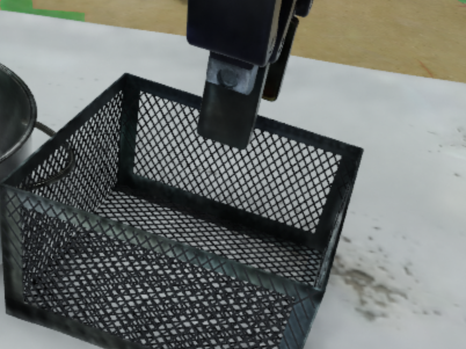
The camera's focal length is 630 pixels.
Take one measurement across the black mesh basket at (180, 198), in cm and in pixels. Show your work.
Actual span ≈ 12.3 cm
Edges: (15, 168), (327, 284)
Apparent span = sqrt((327 - 15)^2 + (284 - 168)^2) = 333 px
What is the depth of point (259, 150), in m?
0.370
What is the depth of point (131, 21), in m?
0.480
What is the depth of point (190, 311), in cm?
25.8
